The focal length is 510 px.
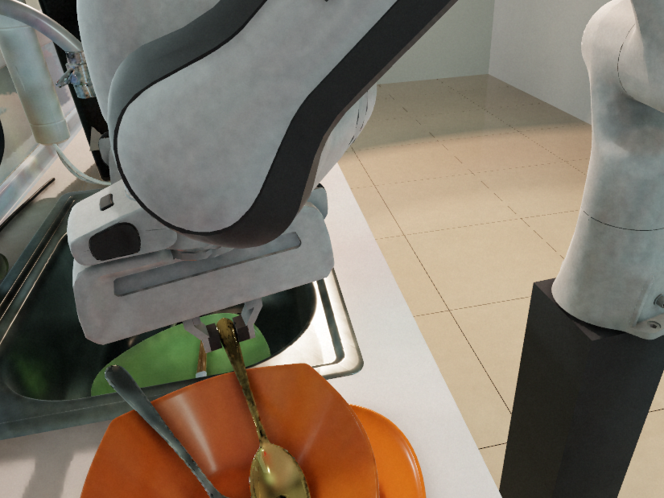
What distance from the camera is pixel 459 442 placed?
429 millimetres

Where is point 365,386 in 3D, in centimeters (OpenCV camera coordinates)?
(3.3, 13.3, 49.2)

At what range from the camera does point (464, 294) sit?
198.3 cm

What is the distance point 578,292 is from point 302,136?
59.0 centimetres

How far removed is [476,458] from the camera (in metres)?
0.415

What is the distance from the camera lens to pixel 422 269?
2153 mm

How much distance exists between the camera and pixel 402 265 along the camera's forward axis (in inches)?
86.25

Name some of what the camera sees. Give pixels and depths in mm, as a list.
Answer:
- metal spoon (269, 494): 375 mm

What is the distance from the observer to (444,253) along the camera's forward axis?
2245 millimetres

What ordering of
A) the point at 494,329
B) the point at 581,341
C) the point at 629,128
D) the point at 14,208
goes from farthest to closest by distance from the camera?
the point at 494,329, the point at 14,208, the point at 581,341, the point at 629,128

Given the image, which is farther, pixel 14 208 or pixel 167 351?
pixel 14 208

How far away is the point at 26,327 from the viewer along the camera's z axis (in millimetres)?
652

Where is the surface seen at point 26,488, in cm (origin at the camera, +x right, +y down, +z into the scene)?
(-24.6, 19.4, 42.7)

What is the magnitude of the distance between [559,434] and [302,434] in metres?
0.532

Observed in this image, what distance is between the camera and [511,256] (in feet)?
7.186

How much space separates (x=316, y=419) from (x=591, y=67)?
1.703ft

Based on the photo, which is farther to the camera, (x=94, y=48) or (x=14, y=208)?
(x=14, y=208)

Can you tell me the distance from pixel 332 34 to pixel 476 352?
1.647 m
